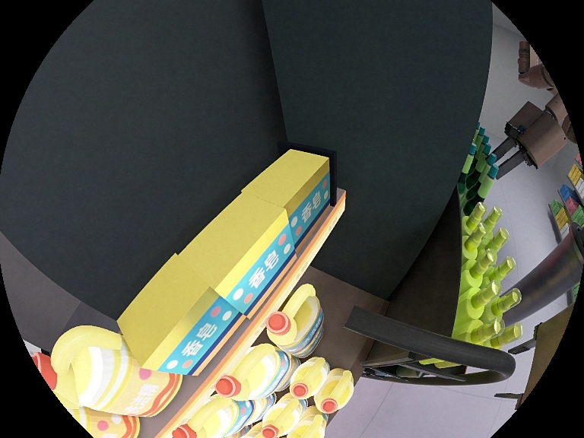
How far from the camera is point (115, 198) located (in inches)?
9.13

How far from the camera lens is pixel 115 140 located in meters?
0.202

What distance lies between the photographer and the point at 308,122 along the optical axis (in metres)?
0.367

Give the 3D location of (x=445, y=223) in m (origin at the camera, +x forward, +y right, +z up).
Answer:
(0.333, 0.312, -0.010)

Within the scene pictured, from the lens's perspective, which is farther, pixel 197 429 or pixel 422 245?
pixel 422 245

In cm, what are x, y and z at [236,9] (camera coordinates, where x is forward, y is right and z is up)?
(24.2, -11.1, 42.3)

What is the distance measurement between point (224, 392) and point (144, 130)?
43.2 centimetres

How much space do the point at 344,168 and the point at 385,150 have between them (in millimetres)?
101

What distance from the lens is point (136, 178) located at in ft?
0.838

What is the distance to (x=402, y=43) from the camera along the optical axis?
173 mm

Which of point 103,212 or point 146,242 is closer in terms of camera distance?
point 103,212

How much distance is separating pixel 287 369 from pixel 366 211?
41.6 centimetres

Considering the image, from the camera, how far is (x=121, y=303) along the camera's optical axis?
27.4 centimetres

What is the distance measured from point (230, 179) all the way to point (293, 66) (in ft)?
0.892

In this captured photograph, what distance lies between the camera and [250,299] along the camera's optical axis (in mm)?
261

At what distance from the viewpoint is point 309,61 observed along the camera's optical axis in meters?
0.269

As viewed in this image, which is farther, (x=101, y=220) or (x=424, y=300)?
(x=424, y=300)
